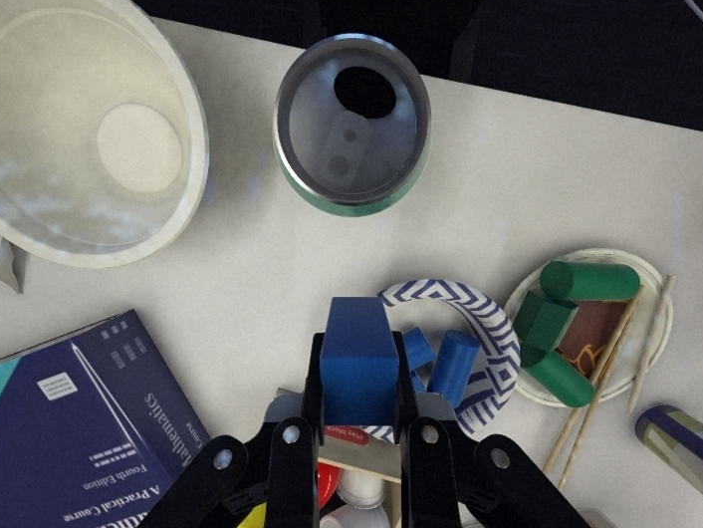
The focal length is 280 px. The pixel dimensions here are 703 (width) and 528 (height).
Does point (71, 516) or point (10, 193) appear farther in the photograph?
point (71, 516)

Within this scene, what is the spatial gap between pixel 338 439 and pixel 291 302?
4.68 inches

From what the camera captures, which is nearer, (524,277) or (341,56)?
(341,56)

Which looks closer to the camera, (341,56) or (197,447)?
(341,56)

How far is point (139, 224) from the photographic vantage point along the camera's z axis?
20.5 cm

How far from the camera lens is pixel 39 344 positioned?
0.25 meters

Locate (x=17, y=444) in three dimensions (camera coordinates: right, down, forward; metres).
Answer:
(-0.264, 0.143, 0.218)

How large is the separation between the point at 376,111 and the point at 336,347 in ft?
0.28

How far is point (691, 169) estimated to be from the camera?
21.7cm

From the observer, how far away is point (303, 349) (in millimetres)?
252

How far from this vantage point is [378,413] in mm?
102

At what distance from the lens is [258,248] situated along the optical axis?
0.23 m

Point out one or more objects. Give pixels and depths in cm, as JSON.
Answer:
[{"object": "green cylindrical block", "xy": [623, 284], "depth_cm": 19.9}, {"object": "green soda can", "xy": [344, 156], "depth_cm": 10.2}, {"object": "blue rectangular block", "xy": [350, 397], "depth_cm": 10.0}, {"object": "wooden skewer", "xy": [615, 332], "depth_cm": 22.1}]

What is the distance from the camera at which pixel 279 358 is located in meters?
0.25

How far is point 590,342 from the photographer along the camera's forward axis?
0.759 feet

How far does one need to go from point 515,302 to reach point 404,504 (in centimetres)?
19.0

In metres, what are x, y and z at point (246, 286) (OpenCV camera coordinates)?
(-0.091, 0.020, 0.238)

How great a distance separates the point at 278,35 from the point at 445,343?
100.3 centimetres
